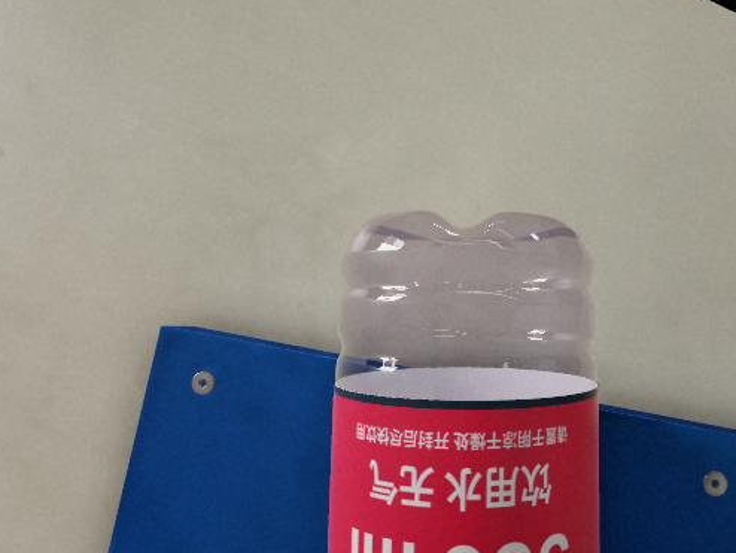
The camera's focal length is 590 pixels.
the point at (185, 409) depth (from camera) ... 20 cm
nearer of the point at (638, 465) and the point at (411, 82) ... The point at (638, 465)
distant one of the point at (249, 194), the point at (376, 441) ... The point at (249, 194)
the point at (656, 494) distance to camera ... 16 cm
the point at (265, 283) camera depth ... 22 cm
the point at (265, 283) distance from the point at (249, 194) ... 3 cm
